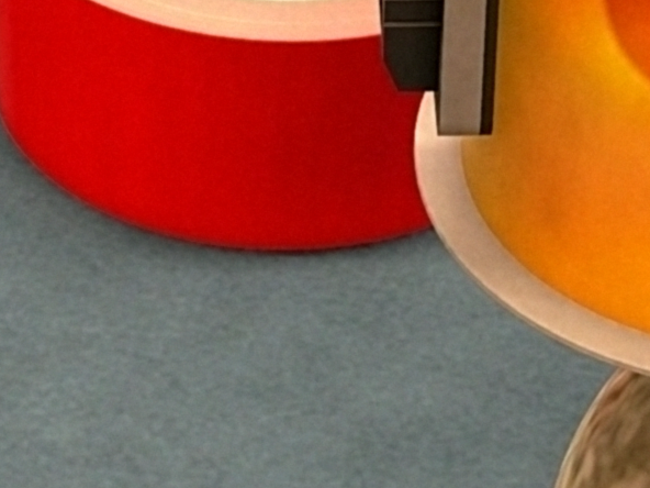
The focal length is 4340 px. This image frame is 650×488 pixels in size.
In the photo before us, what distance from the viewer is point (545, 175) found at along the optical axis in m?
0.53

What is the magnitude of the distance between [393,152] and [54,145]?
0.06 meters

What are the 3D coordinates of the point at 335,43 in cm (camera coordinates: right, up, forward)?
(0.2, 3.3, 71.0)

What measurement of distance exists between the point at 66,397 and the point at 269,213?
5.1 cm

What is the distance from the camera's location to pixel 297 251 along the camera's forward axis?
2.421ft

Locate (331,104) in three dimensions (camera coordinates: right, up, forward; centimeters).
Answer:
(0.1, 2.3, 71.8)

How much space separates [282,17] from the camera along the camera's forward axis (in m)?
0.71

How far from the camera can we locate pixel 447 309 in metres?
0.73

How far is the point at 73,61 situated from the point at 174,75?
21 mm

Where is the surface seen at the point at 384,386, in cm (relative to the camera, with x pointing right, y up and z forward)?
(1.0, -2.3, 71.2)

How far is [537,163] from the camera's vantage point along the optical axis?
53.1 cm

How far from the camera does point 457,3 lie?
1.715 feet

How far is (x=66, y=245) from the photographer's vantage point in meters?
0.74

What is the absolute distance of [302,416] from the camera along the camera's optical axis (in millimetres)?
705

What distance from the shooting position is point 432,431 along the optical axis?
27.69 inches

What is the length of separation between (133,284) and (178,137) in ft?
0.09
